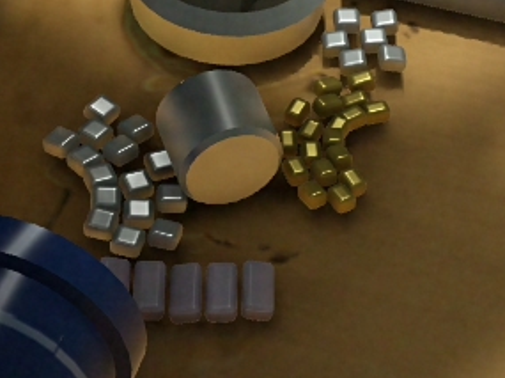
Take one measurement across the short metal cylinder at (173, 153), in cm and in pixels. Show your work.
Real size ≈ 3.2 cm
Edges: (90, 194), (265, 110)
Apparent size = √((265 - 90)² + (194 - 110)²) = 194 px
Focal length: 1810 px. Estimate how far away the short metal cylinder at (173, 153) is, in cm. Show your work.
Depth = focal length · real size / apparent size = 1810 · 3.2 / 194 = 29.9 cm
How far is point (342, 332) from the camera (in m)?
0.289
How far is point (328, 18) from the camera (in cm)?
34.4
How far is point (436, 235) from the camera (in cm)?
30.8
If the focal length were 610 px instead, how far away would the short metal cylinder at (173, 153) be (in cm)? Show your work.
Depth = focal length · real size / apparent size = 610 · 3.2 / 194 = 10.1 cm
